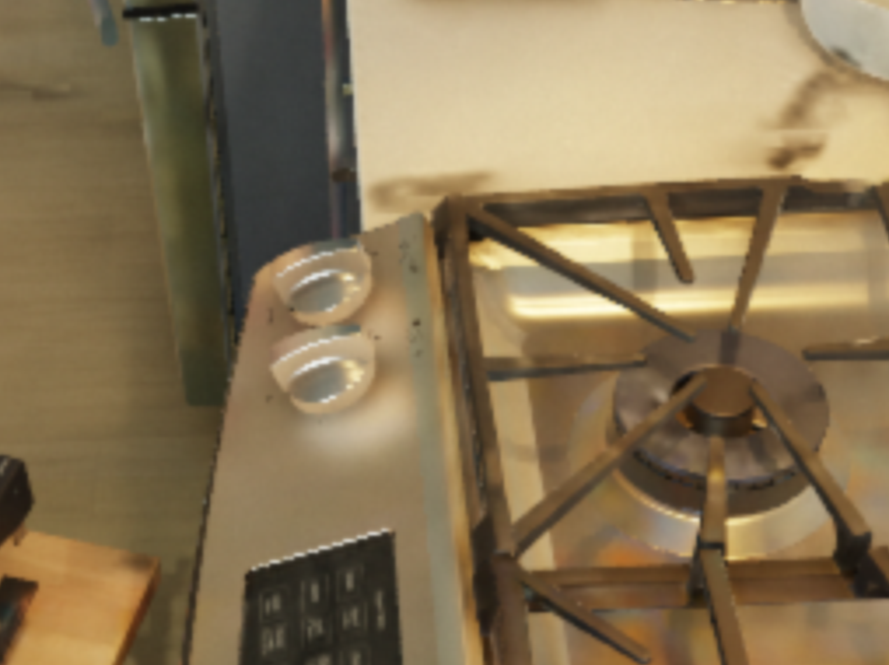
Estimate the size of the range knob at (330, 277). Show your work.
Real size ~ 5.5 cm
Opposite edges: (283, 301), (369, 259)
Size in the image = sqrt((369 - 283)**2 + (301 - 259)**2) = 96 px
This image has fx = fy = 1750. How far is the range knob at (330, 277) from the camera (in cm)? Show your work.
Depth = focal length * real size / size in the image = 1750 * 5.5 / 96 = 100.3 cm
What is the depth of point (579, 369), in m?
0.925
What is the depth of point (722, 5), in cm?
121.9
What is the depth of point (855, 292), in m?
1.053
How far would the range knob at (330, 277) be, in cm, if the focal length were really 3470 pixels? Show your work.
Depth = focal length * real size / size in the image = 3470 * 5.5 / 96 = 198.8 cm
